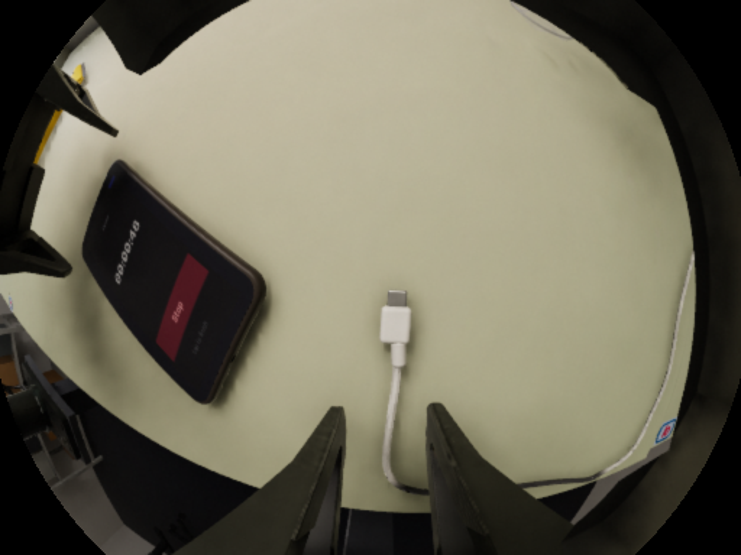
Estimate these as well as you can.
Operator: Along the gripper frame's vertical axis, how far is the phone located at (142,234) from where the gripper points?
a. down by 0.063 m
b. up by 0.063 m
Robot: b
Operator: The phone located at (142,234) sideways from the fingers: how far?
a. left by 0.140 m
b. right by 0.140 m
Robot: a
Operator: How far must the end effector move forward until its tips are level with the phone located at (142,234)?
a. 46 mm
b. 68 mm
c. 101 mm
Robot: a
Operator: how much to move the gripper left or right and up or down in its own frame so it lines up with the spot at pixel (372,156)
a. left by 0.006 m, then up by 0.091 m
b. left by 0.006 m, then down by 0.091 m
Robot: a
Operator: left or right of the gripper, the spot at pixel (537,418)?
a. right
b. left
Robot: a
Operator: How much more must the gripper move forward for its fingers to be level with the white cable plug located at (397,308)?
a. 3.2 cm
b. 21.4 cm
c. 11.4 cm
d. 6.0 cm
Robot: a
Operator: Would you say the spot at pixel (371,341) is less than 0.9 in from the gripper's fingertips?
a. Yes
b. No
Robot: b
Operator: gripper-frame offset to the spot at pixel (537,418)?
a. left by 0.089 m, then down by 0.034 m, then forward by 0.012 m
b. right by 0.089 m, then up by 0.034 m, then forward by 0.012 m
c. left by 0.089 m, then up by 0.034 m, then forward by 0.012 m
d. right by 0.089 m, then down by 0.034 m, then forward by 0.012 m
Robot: d
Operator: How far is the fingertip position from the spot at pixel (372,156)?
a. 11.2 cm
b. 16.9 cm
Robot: a
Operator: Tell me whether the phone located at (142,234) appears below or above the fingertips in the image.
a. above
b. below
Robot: a
